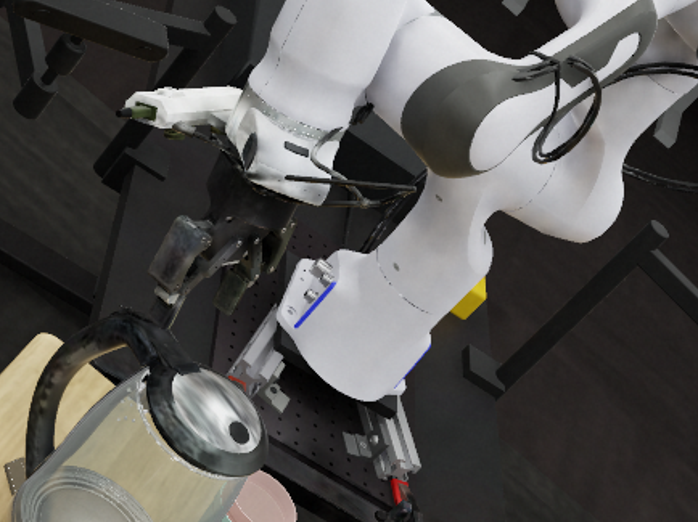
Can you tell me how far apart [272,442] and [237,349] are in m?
0.131

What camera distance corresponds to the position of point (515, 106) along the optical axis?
131.1 cm

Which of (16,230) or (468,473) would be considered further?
(16,230)

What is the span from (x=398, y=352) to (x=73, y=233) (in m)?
1.434

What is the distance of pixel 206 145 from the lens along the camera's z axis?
2271 millimetres

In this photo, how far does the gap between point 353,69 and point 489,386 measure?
1.073 meters

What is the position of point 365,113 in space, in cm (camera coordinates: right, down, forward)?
(1.4, -11.9, 135.7)

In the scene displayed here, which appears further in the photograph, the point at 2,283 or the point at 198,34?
the point at 2,283

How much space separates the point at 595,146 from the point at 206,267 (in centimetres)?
56.6

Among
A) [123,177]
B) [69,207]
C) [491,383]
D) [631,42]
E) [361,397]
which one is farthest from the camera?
[69,207]

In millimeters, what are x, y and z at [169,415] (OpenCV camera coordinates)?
(-148, 127, 1380)

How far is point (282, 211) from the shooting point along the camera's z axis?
135.9 centimetres

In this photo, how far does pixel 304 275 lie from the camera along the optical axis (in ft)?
6.771

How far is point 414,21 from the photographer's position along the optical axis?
1347 mm

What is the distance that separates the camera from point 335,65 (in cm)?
128.9

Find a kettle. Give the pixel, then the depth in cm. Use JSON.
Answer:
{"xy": [129, 511], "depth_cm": 139.5}

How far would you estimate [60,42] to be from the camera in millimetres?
1623

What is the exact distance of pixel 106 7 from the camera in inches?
63.59
